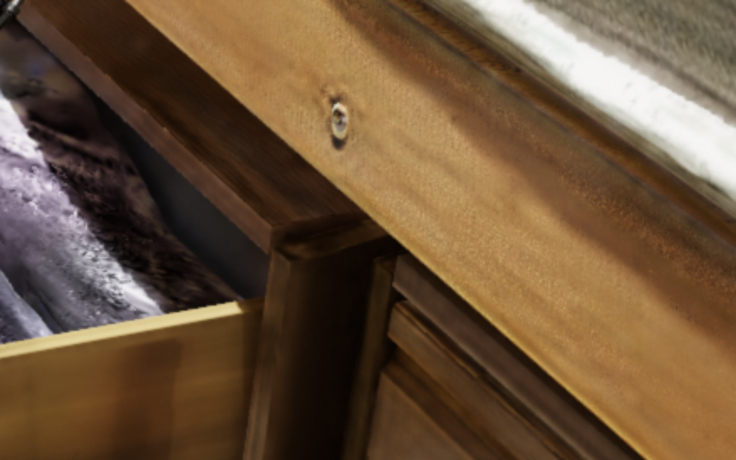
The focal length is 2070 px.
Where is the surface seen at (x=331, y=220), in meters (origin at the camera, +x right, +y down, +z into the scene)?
(-0.021, -0.005, 1.169)

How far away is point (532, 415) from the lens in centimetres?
105.8

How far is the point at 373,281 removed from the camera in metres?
1.150

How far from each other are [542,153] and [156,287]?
49.6cm

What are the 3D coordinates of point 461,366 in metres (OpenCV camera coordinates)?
(0.049, 0.071, 1.092)

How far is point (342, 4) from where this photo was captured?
1.002 metres

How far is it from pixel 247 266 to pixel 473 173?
45.9 centimetres

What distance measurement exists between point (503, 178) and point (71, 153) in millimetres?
593

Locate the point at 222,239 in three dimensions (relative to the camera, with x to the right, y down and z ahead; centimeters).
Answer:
(-9.8, 0.6, 138.9)

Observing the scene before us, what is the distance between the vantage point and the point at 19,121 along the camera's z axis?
4.752ft

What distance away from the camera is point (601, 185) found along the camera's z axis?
85.1cm

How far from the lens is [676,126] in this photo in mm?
801

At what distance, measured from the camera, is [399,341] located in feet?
3.733

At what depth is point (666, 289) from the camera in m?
0.825

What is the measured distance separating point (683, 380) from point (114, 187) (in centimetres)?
68.4

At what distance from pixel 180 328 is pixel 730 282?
440 mm

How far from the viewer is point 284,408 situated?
3.898 ft
